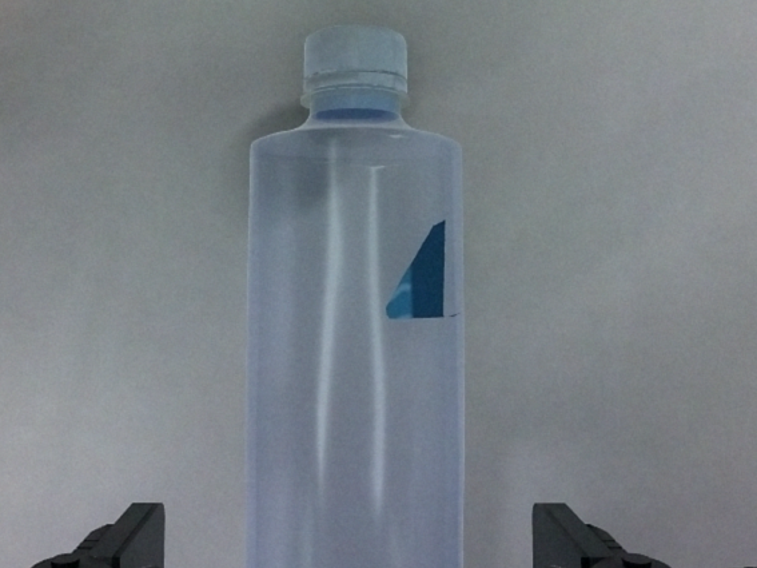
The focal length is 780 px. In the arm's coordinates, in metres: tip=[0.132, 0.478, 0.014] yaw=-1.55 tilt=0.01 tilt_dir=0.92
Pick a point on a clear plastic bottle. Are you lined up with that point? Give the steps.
Clear plastic bottle: at (323, 491)
Going straight down, the gripper lands at: (348, 530)
Error right in the picture ~ -0.006 m
Error up in the picture ~ 0.009 m
Picture right, in the arm's axes = (cos(yaw), sin(yaw)) = (cos(-1.55), sin(-1.55)) = (0.021, -1.000)
Picture up, in the arm's axes = (-sin(yaw), cos(yaw)) = (1.000, 0.021)
Move = error right * picture right + error up * picture up = -0.006 * (0.021, -1.000) + 0.009 * (1.000, 0.021) = (0.009, 0.006) m
Goal = tip + move = (0.132, 0.478) + (0.009, 0.006) = (0.141, 0.484) m
Length of the move = sqrt(0.009**2 + 0.006**2) = 0.011 m
Lined up (within 0.02 m)? 0.011 < 0.02, so yes
